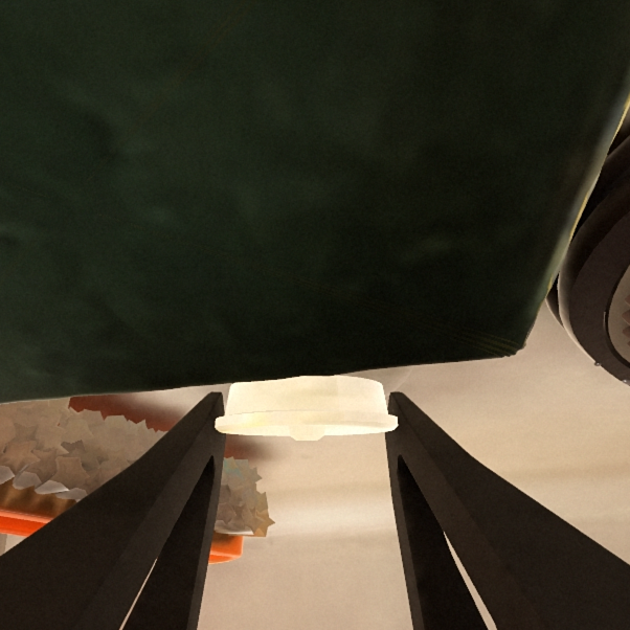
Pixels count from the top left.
### How far does the camera sit from the point at <569, 560>? Round it. Reply in plain English.
The distance from the camera to the point at <569, 560> is 5 centimeters.

### I'm trying to tell which is farther from the camera, the point at <272, 505> or the point at <333, 339>. Reply in plain English.
Between the point at <272, 505> and the point at <333, 339>, the one lying at greater depth is the point at <272, 505>.

### depth of the point at <169, 421>
Round it. Reply in plain English.
The point at <169, 421> has a depth from the camera of 14 centimeters.

### is the point at <298, 594> nearer to camera compared to the point at <159, 568>
Return a boolean.
false

### What's the depth to the point at <7, 370>? Round it. Reply in plain English.
Seen from the camera, the point at <7, 370> lies at a depth of 7 centimeters.

### What's the as-the-crow-flies distance from the point at <169, 421> to the point at <569, 560>? Round it. Reply in plain English.
The Euclidean distance from the point at <169, 421> to the point at <569, 560> measures 12 centimeters.

